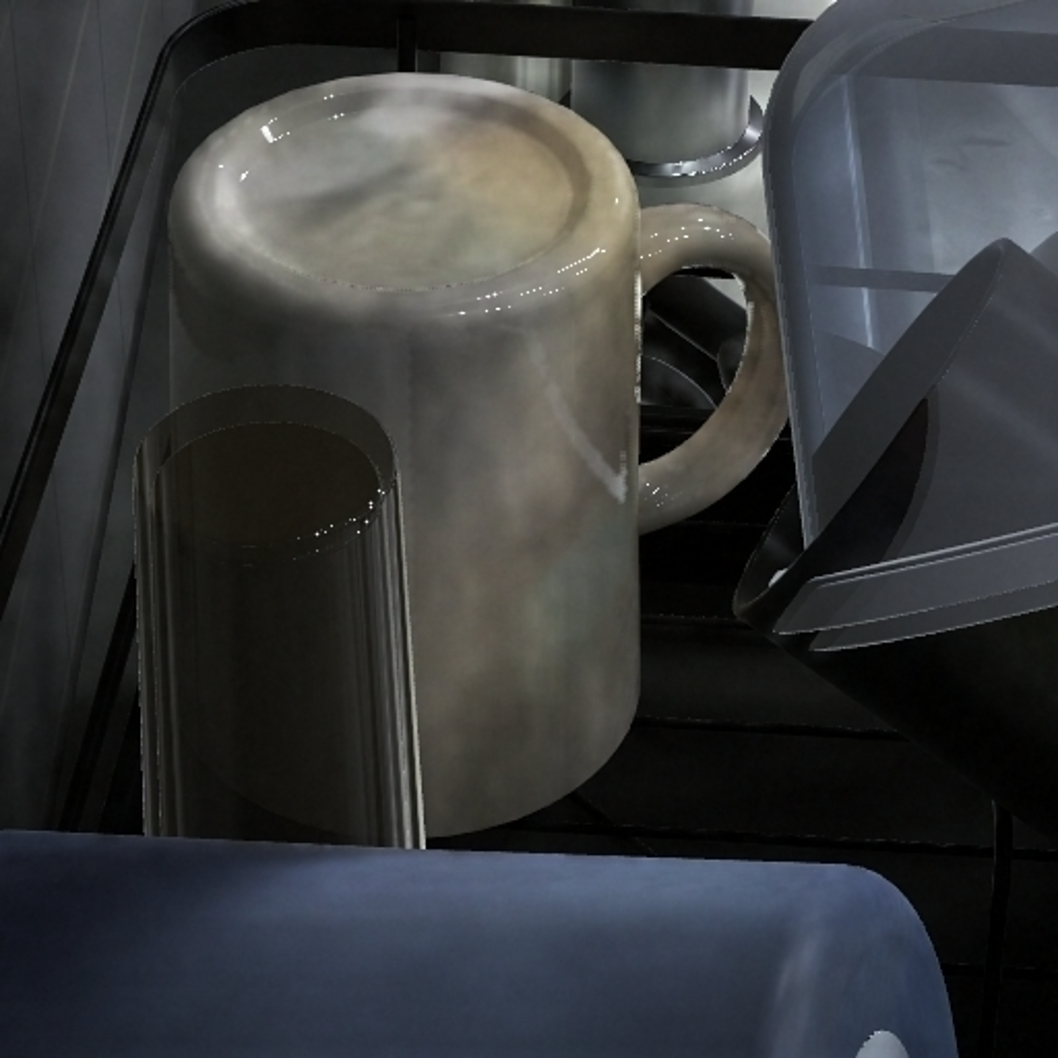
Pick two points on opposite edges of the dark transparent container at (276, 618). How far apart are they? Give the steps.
True span ≈ 3.7 cm
Edges: (138, 623), (408, 614)
Span in pixels = √((408 - 138)² + (623 - 614)²) = 270 px
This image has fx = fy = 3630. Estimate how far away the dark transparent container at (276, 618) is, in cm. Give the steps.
Distance from the camera = focal length × true span / span in pixels = 3630 × 3.7 / 270 = 49.7 cm
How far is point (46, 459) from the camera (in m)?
0.546
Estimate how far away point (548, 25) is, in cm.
64.2
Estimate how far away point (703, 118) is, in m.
0.818
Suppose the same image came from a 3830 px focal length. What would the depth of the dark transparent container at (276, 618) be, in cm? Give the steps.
Distance from the camera = focal length × true span / span in pixels = 3830 × 3.7 / 270 = 52.5 cm
